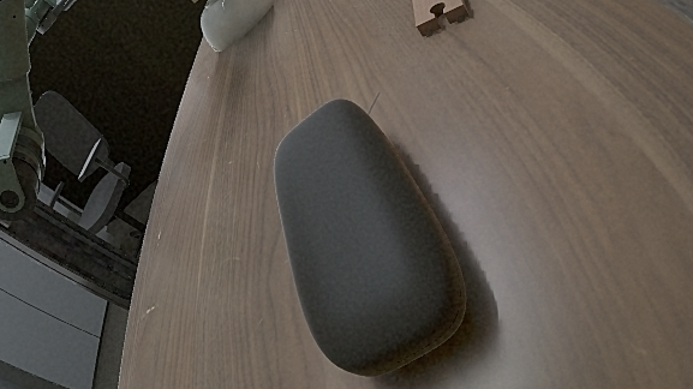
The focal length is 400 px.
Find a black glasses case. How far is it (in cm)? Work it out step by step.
Pixel: (344, 203)
Edge pixels: (291, 270), (427, 202)
Apparent span = √((427 - 291)² + (270 - 202)²) = 152 px
Real span ≈ 6.4 cm
Distance = focal length · real span / apparent span = 400 · 6.4 / 152 = 16.8 cm
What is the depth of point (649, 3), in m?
0.161
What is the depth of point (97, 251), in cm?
101.8
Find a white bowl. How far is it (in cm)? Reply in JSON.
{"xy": [246, 7], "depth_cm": 55.5}
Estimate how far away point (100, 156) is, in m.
2.155
